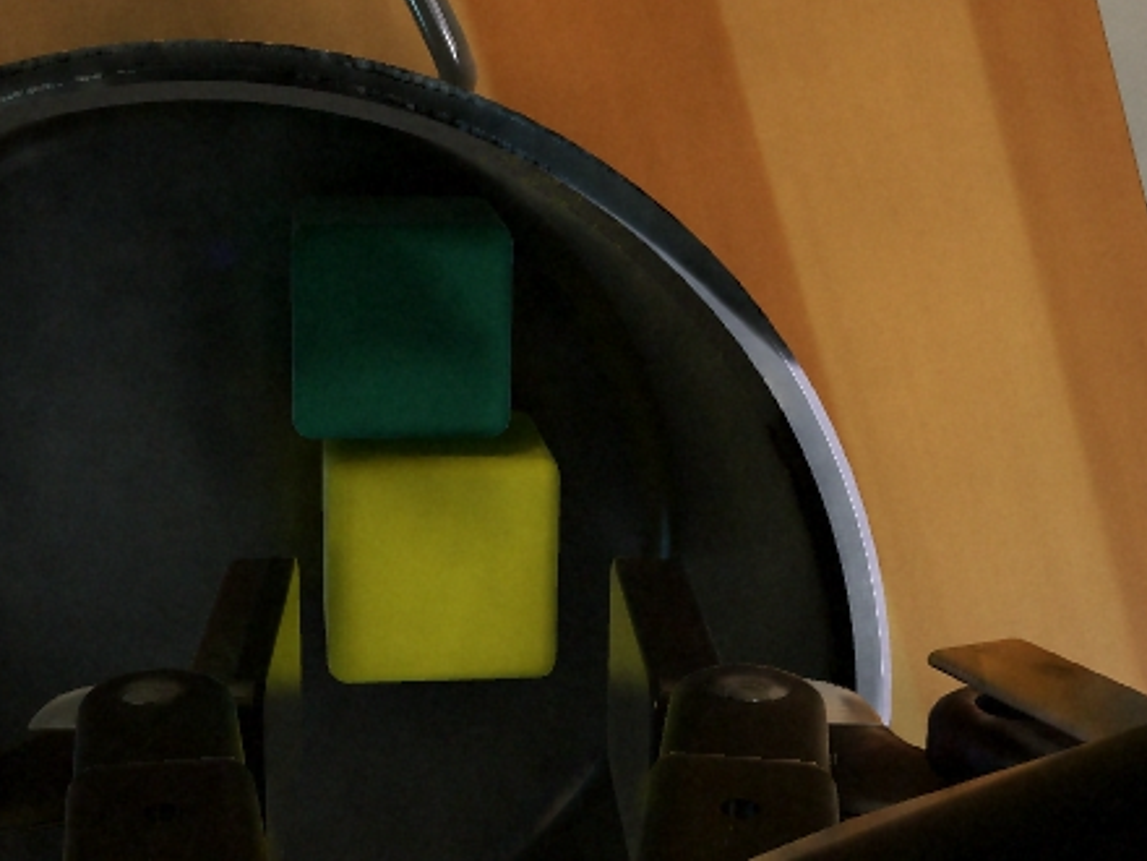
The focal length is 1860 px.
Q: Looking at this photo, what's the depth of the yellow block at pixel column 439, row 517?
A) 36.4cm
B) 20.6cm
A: B
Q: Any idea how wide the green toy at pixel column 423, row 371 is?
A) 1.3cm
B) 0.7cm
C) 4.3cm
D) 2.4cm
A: D
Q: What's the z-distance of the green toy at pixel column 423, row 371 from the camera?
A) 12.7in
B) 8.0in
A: B
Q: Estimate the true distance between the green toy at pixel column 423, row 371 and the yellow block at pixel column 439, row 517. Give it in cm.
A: 1.7cm
